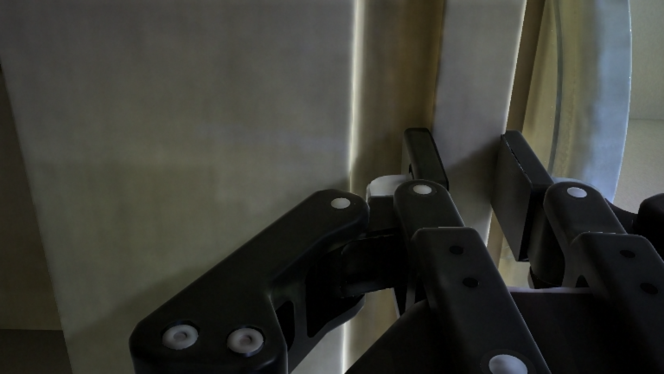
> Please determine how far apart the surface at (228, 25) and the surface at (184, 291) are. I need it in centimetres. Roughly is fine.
8 centimetres
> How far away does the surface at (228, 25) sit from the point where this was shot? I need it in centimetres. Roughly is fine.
15 centimetres
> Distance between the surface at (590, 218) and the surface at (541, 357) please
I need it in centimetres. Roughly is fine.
5 centimetres
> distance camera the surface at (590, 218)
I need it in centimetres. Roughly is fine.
12 centimetres
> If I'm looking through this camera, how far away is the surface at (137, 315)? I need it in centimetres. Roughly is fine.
19 centimetres
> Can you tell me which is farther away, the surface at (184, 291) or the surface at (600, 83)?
the surface at (600, 83)
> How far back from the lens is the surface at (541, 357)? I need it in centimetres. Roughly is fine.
8 centimetres
